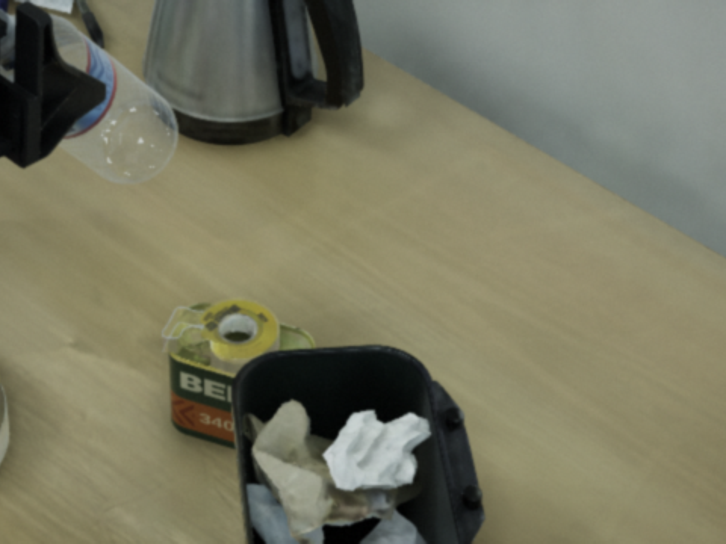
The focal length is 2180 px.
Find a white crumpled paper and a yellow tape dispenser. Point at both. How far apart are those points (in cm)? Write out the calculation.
White crumpled paper: pixel (377, 443), depth ≈ 133.0 cm
Yellow tape dispenser: pixel (221, 316), depth ≈ 148.7 cm
Offset across the image ≈ 12.6 cm
Depth offset = 148.7 - 133.0 = 15.7 cm
Total distance = sqrt(offset across the image^2 + depth offset^2) = sqrt(12.6^2 + 15.7^2) = 20.1 cm
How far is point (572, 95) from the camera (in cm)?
185.6
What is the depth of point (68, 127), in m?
1.296
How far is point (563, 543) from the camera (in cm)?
148.6
